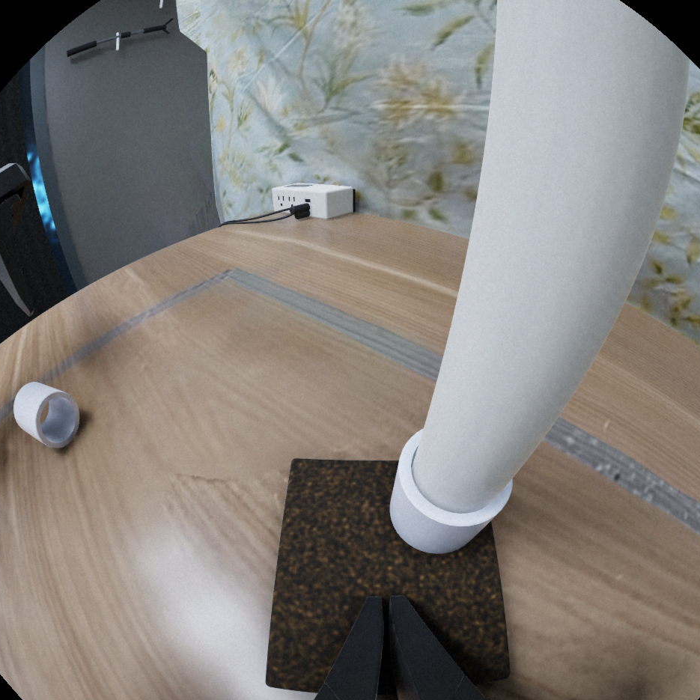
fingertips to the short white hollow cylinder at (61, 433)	Left: 7.5 inches, up: 1.0 inches, forward: 2.4 inches
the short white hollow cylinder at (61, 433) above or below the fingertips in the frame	Above
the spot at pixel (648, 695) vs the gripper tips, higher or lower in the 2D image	Lower
